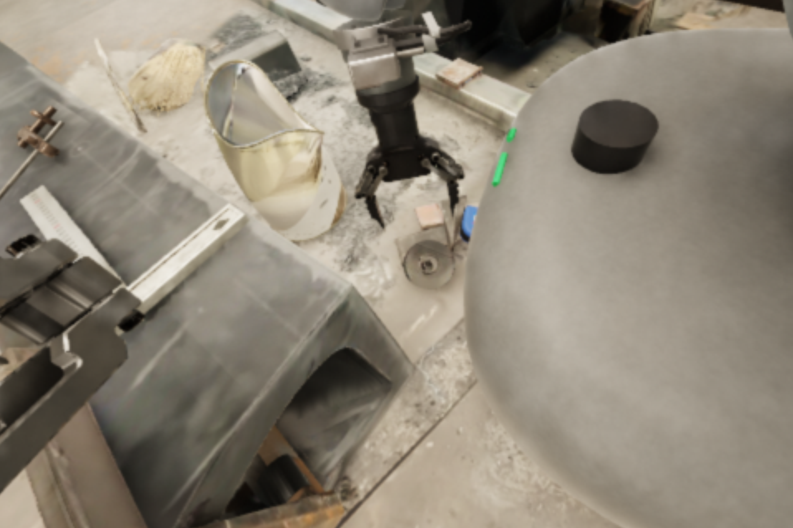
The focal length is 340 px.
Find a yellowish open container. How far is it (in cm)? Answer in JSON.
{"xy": [285, 186], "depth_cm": 53.4}
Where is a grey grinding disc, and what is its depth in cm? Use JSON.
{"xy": [421, 250], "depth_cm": 55.6}
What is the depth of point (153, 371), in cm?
24.8
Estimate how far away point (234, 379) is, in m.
0.228
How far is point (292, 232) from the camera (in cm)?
60.5
